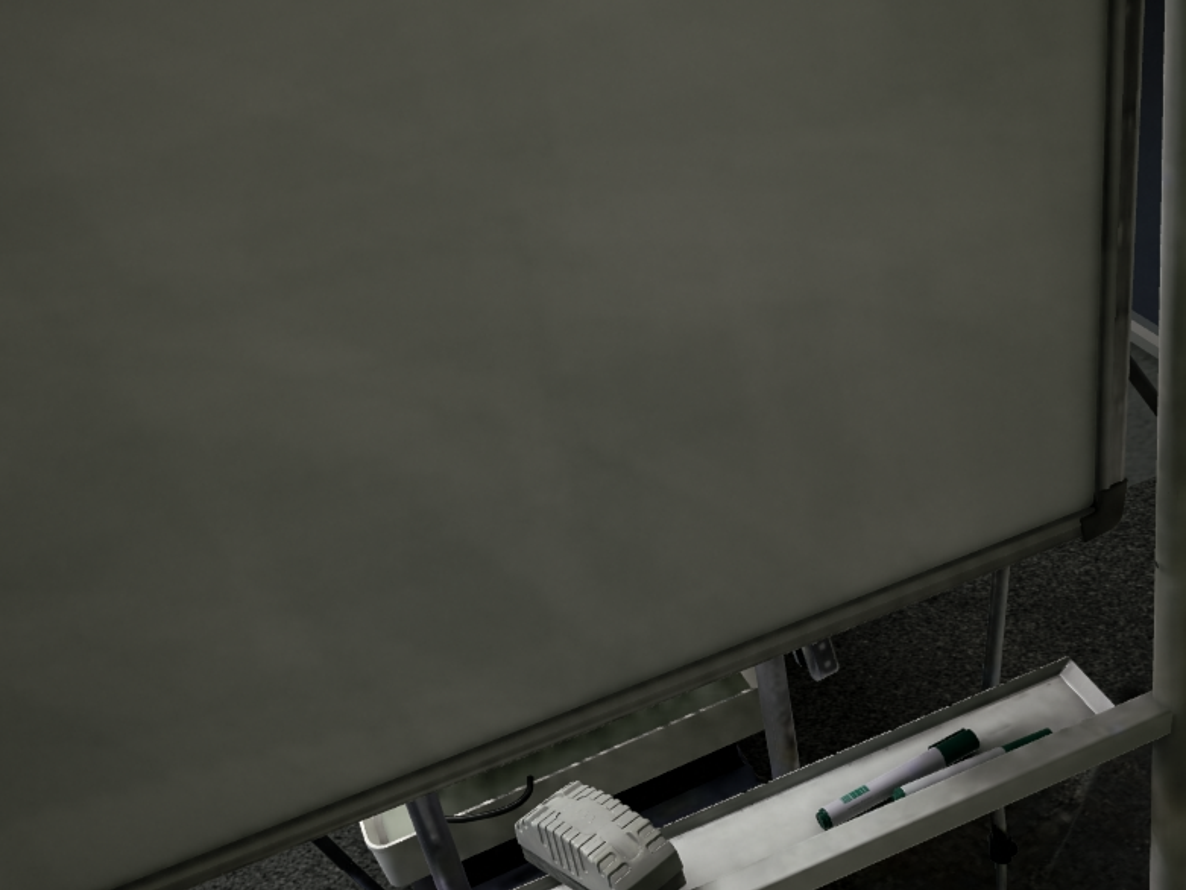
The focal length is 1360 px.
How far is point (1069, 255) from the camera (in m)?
0.822
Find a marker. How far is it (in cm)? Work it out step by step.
Location: (846, 807)
Opposite edges: (818, 822), (942, 755)
Size in the image = √((942 - 818)² + (822 - 755)²) = 141 px
Actual size ≈ 11.3 cm
Depth = focal length × actual size / size in the image = 1360 × 11.3 / 141 = 109.0 cm
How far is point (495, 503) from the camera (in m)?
0.770
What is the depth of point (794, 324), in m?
0.778
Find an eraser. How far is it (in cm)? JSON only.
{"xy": [605, 839], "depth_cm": 98.6}
